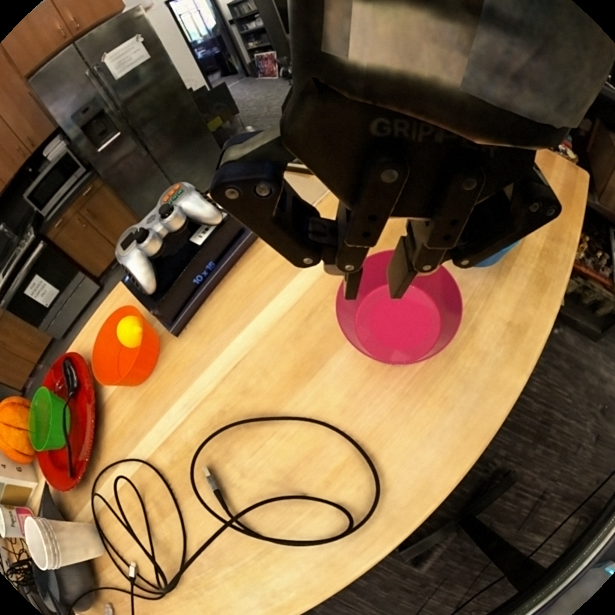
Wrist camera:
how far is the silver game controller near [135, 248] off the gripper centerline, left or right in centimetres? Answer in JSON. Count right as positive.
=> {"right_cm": -26}
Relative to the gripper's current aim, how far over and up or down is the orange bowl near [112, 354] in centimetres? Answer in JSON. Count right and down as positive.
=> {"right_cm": -35, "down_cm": 1}
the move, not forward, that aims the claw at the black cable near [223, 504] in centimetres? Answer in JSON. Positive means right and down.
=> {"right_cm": -13, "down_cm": 18}
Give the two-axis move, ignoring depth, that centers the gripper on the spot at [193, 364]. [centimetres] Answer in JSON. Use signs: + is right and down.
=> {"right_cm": -19, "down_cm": 2}
